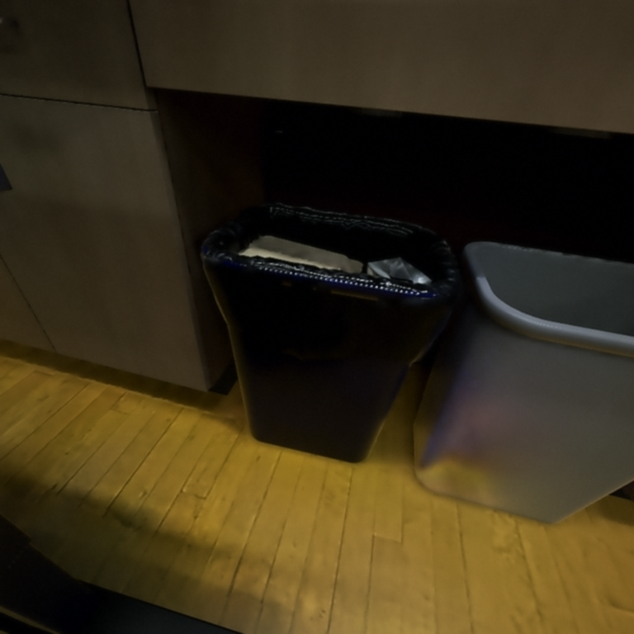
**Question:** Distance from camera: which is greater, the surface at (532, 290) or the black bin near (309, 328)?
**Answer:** surface at (532, 290)

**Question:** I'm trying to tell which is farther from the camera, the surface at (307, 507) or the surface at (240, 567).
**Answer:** surface at (307, 507)

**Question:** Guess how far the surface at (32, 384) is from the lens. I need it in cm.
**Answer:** 83.4

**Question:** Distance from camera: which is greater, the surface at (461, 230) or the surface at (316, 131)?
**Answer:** surface at (316, 131)

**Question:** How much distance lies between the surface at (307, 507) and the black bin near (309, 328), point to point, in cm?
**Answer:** 42.1

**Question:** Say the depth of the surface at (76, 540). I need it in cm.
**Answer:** 56.1

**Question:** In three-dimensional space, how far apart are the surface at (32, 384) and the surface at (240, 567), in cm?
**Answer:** 75.7

